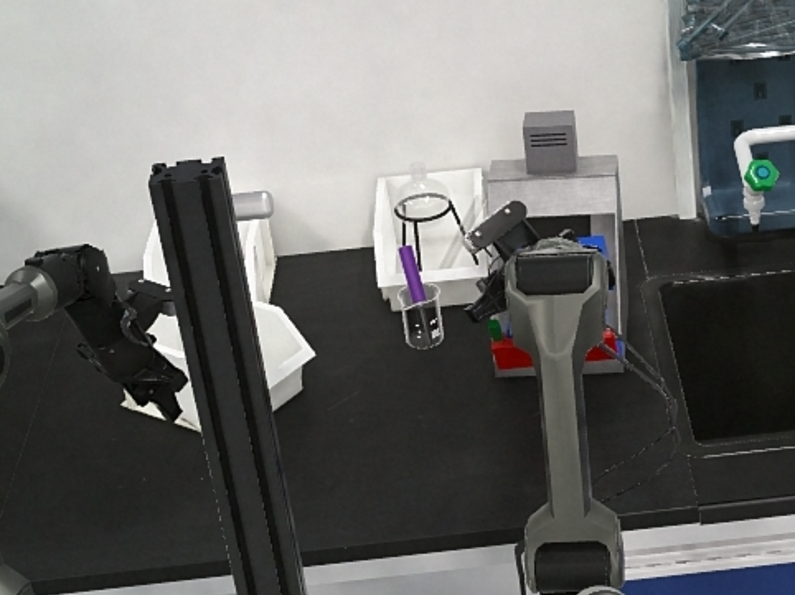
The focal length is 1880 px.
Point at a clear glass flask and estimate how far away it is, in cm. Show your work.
Location: (413, 193)
Edges: (404, 184), (446, 206)
Size in pixels = sqrt((446 - 404)^2 + (206 - 184)^2) = 47 px
Physical size: about 6.6 cm
Depth = focal length * physical size / size in pixels = 1880 * 6.6 / 47 = 264.0 cm
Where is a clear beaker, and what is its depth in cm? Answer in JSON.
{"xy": [418, 315], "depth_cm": 246.9}
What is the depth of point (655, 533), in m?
2.19
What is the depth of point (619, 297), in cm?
238.7
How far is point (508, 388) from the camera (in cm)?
239.9
